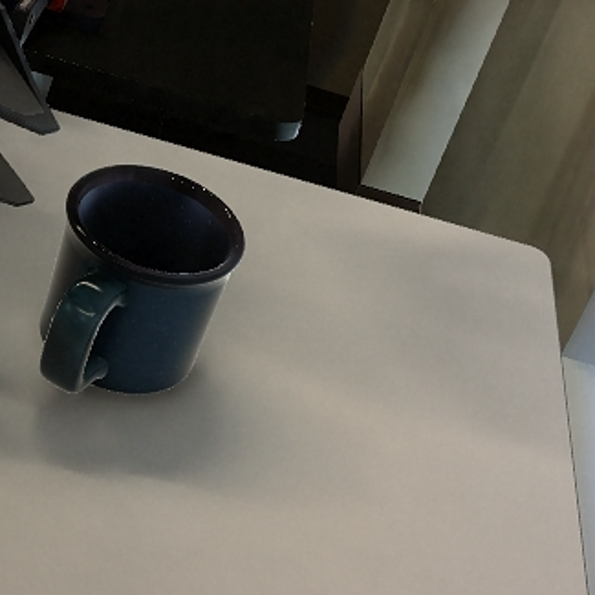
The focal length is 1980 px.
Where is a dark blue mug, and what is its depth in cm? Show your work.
Pixel: (151, 238)
Edges: (118, 393), (167, 170)
Size in the image = √((167 - 118)² + (393 - 170)²) = 228 px
Physical size ≈ 13.4 cm
Depth = focal length · physical size / size in the image = 1980 · 13.4 / 228 = 116.4 cm
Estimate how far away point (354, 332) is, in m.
1.262
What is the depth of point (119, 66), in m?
1.372
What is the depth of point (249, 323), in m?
1.233
